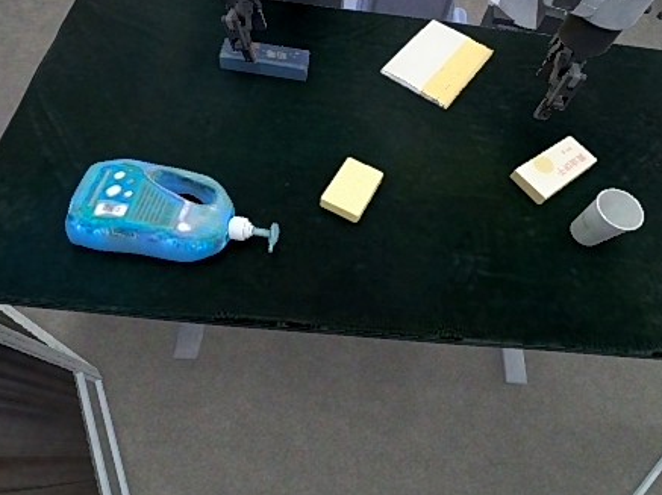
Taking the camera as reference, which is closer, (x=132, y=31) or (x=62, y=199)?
(x=62, y=199)

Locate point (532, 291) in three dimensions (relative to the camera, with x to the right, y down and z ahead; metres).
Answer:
(0.320, 0.070, 0.685)

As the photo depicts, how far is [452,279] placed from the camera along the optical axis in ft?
2.236

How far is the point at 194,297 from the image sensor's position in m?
0.632

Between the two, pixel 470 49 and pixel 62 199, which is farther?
pixel 470 49

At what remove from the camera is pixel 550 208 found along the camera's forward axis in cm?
75.8

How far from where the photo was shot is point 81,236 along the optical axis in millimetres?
613

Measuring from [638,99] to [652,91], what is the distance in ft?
0.156

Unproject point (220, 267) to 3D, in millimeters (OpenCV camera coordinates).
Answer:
(-168, 30, 656)

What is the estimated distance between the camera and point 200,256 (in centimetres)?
63.1

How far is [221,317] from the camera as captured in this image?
24.55 inches

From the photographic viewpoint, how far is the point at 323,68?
2.800 feet

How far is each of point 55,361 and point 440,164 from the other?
3.108 feet

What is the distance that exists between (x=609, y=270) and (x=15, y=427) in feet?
3.435

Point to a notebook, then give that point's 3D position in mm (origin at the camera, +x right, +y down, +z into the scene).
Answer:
[414, 67], at (170, -367, 866)

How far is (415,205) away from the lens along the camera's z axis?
0.735 metres

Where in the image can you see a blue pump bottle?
[152, 224]

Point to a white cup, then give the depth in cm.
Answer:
(612, 205), 70.3 cm

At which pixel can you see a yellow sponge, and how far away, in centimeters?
(344,200), 69.6 centimeters

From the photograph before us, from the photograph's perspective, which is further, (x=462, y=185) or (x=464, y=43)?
(x=464, y=43)

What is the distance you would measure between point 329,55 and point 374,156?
0.265m
